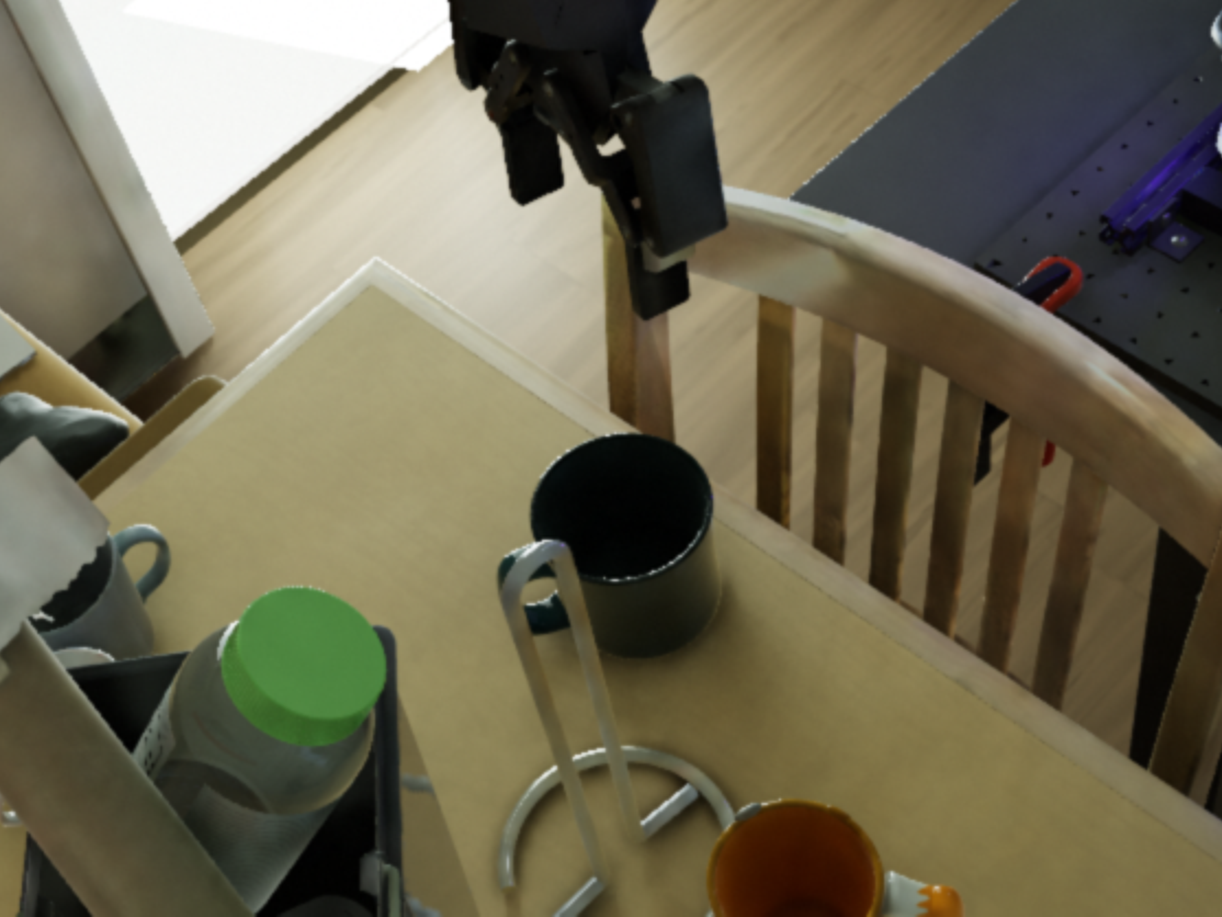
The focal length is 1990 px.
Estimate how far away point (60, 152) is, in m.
2.17
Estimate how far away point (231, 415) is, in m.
1.35
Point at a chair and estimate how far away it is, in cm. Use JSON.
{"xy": [894, 275], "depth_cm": 116.8}
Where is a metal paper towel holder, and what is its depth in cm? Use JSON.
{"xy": [536, 672], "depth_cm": 89.8}
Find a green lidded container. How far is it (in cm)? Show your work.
Pixel: (314, 641)
Edges: (237, 622), (369, 710)
Span in pixels = √((369 - 237)² + (710 - 622)²) = 159 px
Real span ≈ 5.8 cm
Distance from the camera = focal length × real span / span in pixels = 1990 × 5.8 / 159 = 72.6 cm
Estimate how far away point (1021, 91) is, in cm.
136.0
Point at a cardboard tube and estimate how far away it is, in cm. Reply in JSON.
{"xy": [49, 529], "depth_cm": 76.5}
